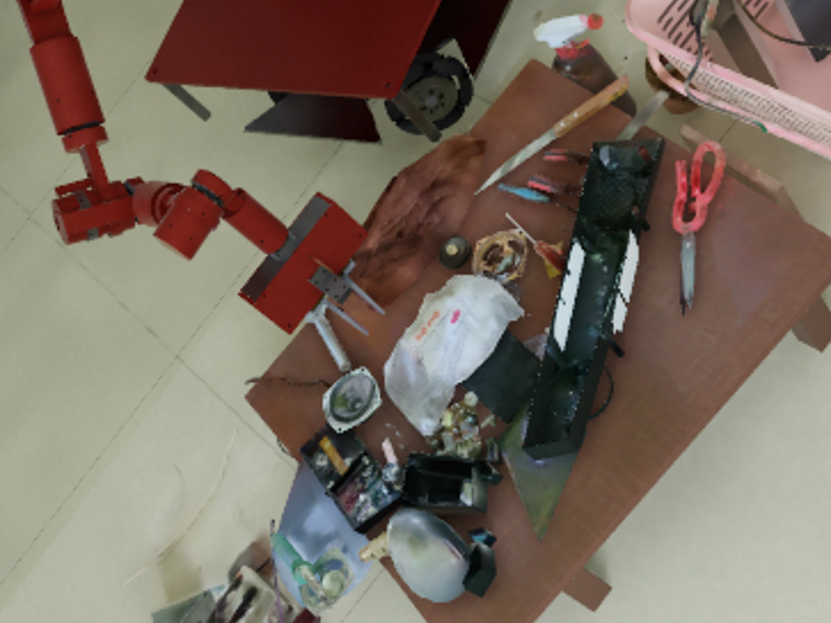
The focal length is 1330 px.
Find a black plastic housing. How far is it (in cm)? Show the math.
Pixel: (610, 225)
Opposite edges: (558, 289), (624, 304)
Apparent size = sqrt((624 - 558)^2 + (304 - 289)^2) = 68 px
Real size ≈ 8.6 cm
Depth = focal length * real size / apparent size = 1330 * 8.6 / 68 = 168.2 cm
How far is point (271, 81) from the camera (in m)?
2.038
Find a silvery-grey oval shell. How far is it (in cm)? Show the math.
Pixel: (436, 576)
Opposite edges: (387, 532), (487, 590)
Apparent size = sqrt((487 - 387)^2 + (590 - 532)^2) = 116 px
Real size ≈ 14.4 cm
Depth = focal length * real size / apparent size = 1330 * 14.4 / 116 = 165.1 cm
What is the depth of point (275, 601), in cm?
192.0
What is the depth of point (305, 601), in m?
1.722
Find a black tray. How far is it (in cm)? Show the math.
Pixel: (381, 495)
Opposite edges: (325, 494), (375, 456)
Apparent size = sqrt((375 - 325)^2 + (494 - 456)^2) = 63 px
Real size ≈ 8.3 cm
Depth = focal length * real size / apparent size = 1330 * 8.3 / 63 = 175.2 cm
